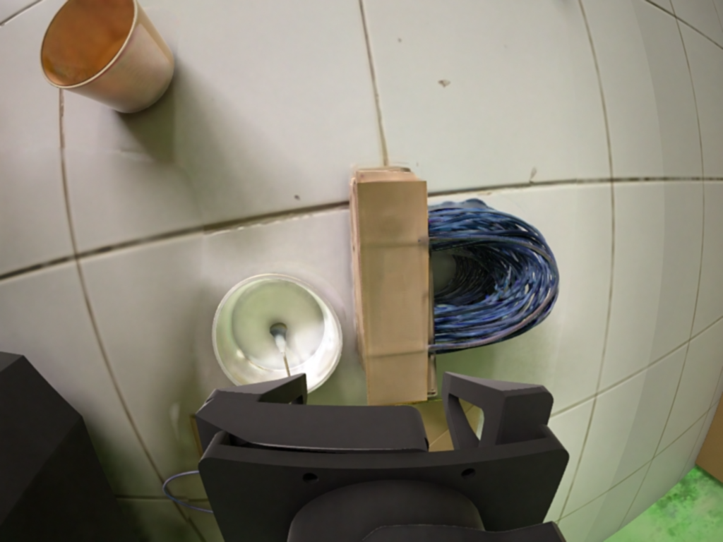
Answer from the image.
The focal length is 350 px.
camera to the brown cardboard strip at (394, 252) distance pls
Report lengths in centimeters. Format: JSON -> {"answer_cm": 22.8}
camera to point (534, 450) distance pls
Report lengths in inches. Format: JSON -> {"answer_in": 3.0}
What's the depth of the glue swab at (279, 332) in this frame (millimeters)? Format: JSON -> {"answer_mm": 295}
